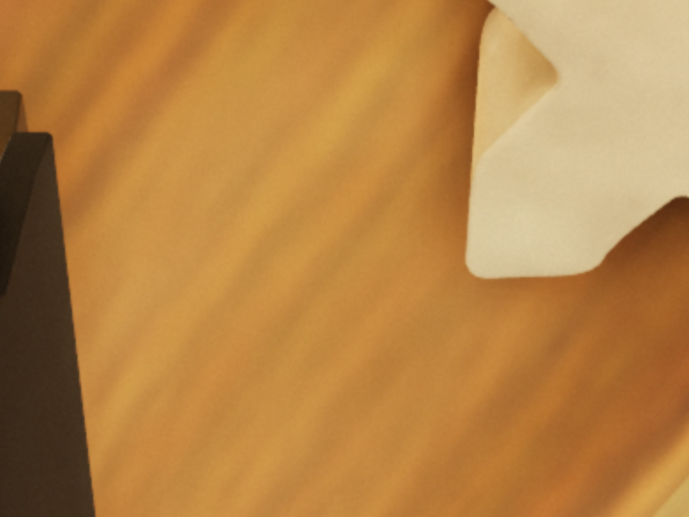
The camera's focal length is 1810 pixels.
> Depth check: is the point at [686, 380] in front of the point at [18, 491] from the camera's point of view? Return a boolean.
false
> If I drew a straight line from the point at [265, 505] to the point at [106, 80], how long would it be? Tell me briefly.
Just about 36 mm.
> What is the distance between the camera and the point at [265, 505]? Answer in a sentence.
The camera is 140 mm from the point at [265, 505].
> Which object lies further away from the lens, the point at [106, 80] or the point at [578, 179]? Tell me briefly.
the point at [106, 80]
